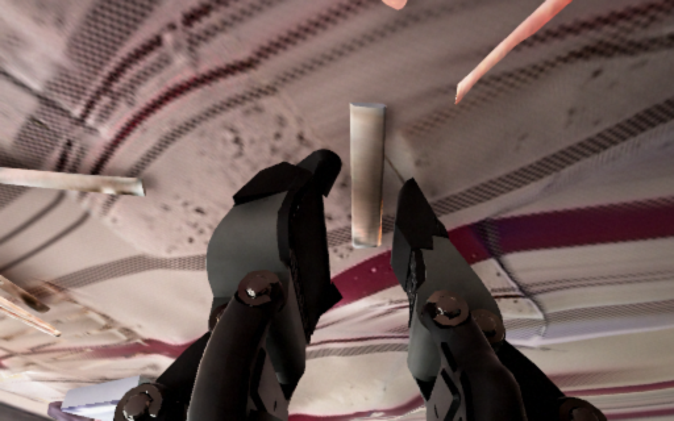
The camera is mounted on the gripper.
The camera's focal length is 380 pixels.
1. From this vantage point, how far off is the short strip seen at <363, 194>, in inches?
I'd say 5.3 in.
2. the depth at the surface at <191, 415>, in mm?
62 mm or so.
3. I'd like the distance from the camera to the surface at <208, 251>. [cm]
The camera is 8.7 cm from the surface at <208, 251>.
